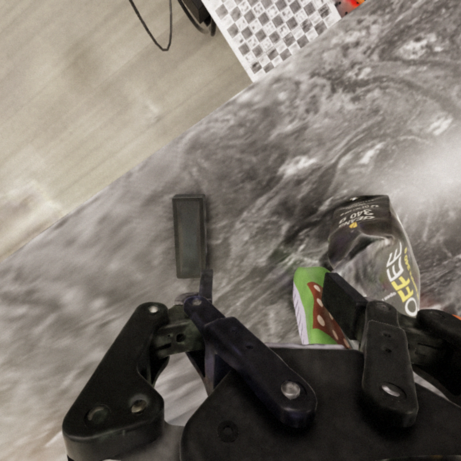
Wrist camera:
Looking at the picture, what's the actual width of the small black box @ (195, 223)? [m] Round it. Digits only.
0.05
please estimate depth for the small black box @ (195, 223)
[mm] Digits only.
349
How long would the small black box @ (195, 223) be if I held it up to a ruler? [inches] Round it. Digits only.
5
